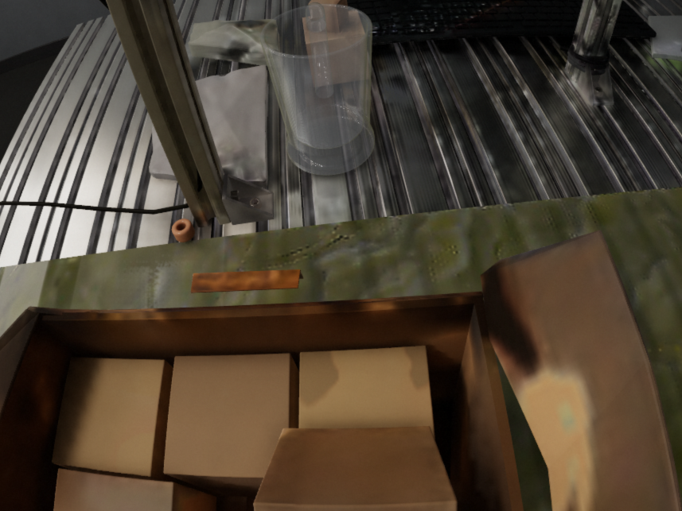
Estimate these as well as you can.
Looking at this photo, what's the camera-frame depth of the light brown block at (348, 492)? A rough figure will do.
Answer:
~13 cm
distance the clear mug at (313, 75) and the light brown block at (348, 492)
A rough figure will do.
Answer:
~28 cm
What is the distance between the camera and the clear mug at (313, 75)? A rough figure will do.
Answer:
~33 cm
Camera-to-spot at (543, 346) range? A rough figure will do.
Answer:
~15 cm
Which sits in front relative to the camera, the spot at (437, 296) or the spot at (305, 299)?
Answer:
the spot at (437, 296)
